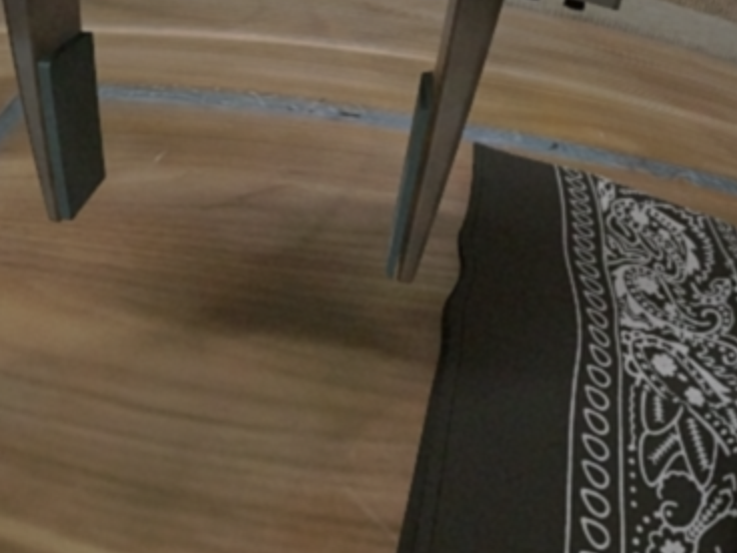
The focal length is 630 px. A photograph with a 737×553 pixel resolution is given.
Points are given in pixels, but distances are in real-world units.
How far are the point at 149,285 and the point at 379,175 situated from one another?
12.0cm

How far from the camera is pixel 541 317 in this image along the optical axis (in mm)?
228

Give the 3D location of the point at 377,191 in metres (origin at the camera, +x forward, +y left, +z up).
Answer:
(0.280, -0.004, 0.038)

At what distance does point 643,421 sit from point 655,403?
1.0 cm

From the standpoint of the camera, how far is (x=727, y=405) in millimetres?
199

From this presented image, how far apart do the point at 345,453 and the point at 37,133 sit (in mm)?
121

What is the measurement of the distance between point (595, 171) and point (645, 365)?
13.8 cm

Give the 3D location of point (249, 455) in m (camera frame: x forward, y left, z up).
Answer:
(0.175, 0.034, -0.052)

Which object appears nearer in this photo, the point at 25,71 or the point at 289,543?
the point at 25,71

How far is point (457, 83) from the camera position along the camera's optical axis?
4.51 inches

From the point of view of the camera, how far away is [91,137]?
14.7 cm

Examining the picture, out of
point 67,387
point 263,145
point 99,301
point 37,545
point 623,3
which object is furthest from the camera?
point 623,3

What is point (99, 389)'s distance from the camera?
0.602 feet

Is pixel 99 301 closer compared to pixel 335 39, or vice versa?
pixel 99 301

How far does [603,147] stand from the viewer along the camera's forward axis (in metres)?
0.34

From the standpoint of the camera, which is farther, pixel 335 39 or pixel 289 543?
pixel 335 39

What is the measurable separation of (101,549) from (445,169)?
128 millimetres

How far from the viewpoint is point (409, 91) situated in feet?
1.19

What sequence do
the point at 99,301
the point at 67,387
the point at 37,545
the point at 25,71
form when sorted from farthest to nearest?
the point at 99,301, the point at 67,387, the point at 37,545, the point at 25,71

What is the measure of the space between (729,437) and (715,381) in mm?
34

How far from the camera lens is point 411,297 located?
232 mm

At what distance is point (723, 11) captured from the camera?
0.51m

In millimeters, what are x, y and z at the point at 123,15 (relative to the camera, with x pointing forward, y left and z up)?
(419, 179, 196)
